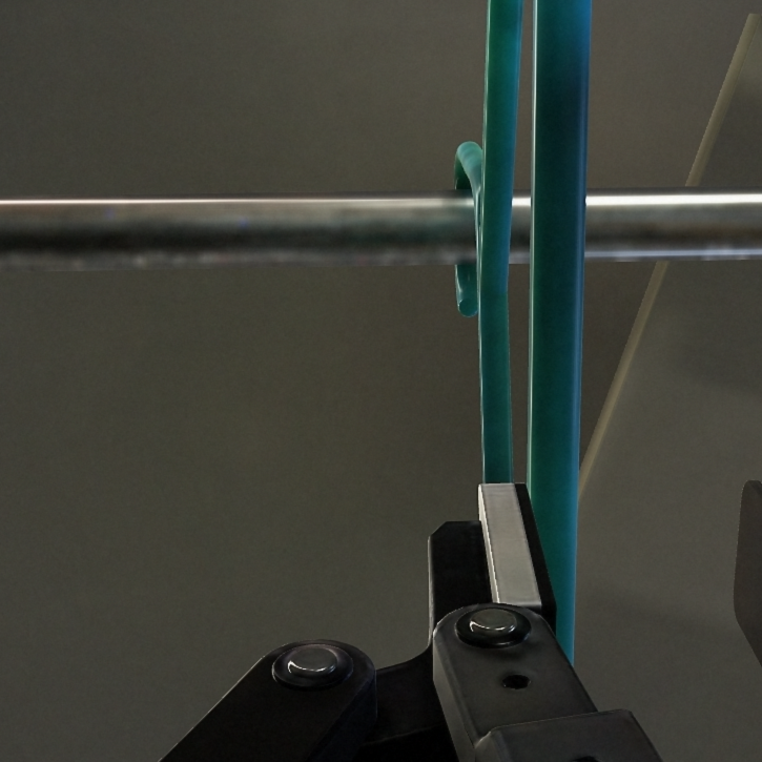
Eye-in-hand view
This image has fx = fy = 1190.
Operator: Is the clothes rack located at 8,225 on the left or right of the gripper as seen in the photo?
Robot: left
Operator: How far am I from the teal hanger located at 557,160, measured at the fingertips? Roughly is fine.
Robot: approx. 0.06 metres
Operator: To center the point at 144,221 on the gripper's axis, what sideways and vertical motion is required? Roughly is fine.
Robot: 0.11 metres left and 0.00 metres up
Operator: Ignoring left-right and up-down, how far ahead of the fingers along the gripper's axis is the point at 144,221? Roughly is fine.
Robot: approx. 0.24 metres
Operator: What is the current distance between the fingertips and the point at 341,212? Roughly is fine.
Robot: approx. 0.24 metres
